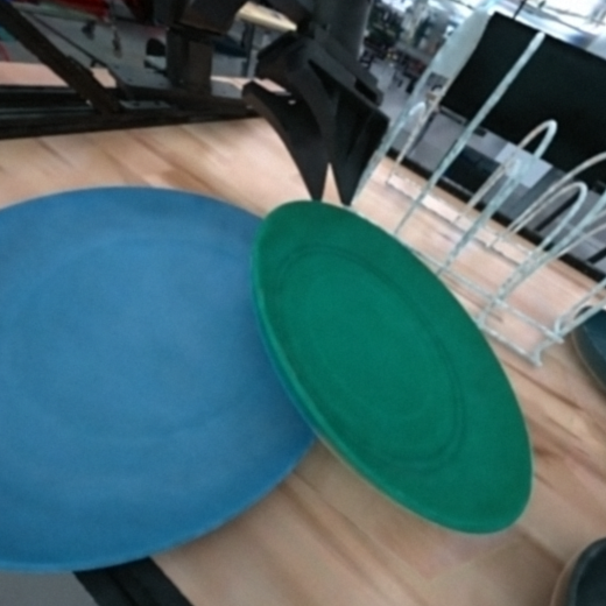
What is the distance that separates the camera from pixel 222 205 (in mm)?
273

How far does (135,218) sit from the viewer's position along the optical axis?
0.796 feet

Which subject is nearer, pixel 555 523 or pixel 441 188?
pixel 555 523

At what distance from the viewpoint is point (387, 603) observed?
152 mm

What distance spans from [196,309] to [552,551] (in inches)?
11.72

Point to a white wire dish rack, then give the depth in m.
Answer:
(463, 47), 0.287 m

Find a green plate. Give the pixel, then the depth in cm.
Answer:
[364, 372], 20.0 cm

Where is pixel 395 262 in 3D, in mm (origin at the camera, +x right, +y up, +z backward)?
(105, 48, -306)

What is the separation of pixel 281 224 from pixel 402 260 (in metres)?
0.160

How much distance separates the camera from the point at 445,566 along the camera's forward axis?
0.170 meters

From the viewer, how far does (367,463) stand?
149 mm

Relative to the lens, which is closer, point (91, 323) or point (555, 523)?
point (91, 323)

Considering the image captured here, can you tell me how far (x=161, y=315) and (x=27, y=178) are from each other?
0.632ft

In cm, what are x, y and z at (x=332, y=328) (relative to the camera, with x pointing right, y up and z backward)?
(2.3, -1.7, -20.8)

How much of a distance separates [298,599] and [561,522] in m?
0.203

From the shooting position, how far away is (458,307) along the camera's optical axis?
292 millimetres

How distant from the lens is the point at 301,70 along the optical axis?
171 millimetres

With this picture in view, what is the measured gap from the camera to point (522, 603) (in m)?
0.172

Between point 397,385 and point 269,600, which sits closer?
point 269,600
